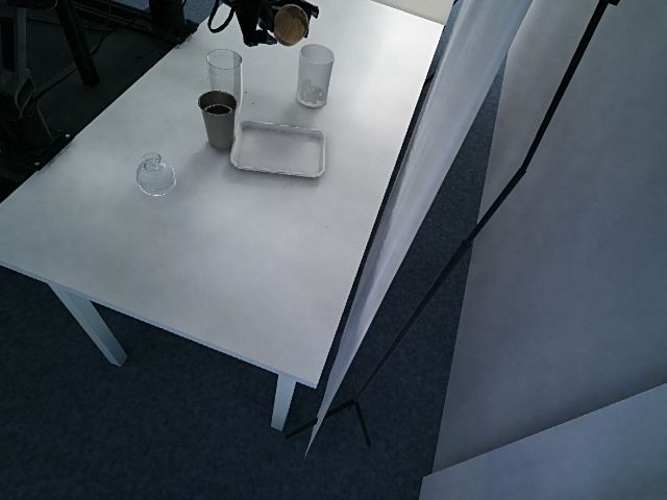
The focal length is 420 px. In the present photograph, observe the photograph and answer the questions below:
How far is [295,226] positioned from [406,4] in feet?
4.101

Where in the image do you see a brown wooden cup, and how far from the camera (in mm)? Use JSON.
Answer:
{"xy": [290, 15], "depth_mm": 937}

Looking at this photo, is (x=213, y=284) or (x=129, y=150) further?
(x=129, y=150)

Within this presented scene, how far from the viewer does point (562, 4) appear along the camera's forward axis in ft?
6.697

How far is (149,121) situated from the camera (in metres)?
1.114

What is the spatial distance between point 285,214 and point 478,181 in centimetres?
157.3

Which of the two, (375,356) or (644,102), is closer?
(644,102)

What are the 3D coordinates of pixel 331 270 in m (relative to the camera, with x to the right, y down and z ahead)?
(-0.003, 0.045, 0.941)

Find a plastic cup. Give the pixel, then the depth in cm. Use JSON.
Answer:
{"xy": [312, 72], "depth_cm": 115.6}

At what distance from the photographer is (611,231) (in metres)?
0.889

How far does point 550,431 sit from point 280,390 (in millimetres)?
607

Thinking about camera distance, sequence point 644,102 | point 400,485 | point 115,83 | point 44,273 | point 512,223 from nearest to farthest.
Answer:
point 44,273
point 644,102
point 115,83
point 400,485
point 512,223

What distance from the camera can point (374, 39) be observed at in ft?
5.002

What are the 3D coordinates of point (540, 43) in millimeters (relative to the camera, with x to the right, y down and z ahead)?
(1082, -1083, 2197)

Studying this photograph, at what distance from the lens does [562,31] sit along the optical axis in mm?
1859

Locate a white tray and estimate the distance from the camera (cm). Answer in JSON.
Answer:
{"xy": [310, 150], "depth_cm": 114.2}

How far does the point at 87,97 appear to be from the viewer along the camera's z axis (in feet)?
3.758

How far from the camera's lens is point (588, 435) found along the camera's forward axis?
684 mm

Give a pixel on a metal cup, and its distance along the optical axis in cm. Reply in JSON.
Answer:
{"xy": [216, 120], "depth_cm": 100.4}

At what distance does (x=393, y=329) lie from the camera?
1.695 meters

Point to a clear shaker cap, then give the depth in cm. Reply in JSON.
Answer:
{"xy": [148, 176], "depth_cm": 94.6}

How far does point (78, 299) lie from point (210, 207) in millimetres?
438
